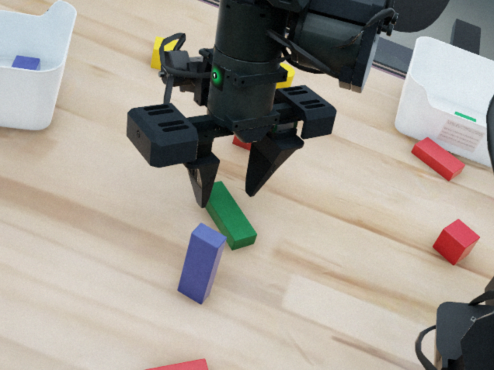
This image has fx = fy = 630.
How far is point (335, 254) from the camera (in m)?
0.62
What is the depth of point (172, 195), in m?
0.62
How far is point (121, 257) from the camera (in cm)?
55.0
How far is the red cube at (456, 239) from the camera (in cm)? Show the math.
Physical span ~ 4.1 cm
Endpoints: (442, 256), (468, 227)
Apparent span = sqrt((468 - 442)**2 + (256 - 227)**2) = 39 px
Distance from the camera = focal length * physical span / apparent span = 630 * 4.1 / 39 = 66.2 cm
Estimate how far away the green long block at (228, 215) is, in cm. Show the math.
Physical span ~ 2.9 cm
Endpoints: (216, 225), (240, 208)
Apparent span = sqrt((240 - 216)**2 + (225 - 208)**2) = 29 px
Distance from the camera = focal length * physical span / apparent span = 630 * 2.9 / 29 = 63.0 cm
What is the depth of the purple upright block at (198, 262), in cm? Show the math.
Physical span ~ 2.8 cm
Endpoints: (185, 258), (217, 268)
Apparent span = sqrt((217 - 185)**2 + (268 - 258)**2) = 34 px
Distance from the camera = focal length * physical span / apparent span = 630 * 2.8 / 34 = 51.9 cm
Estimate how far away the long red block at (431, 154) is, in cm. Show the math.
Physical span ~ 6.4 cm
Endpoints: (416, 142), (458, 174)
Apparent span = sqrt((458 - 416)**2 + (174 - 142)**2) = 53 px
Distance from the camera = focal length * physical span / apparent span = 630 * 6.4 / 53 = 76.1 cm
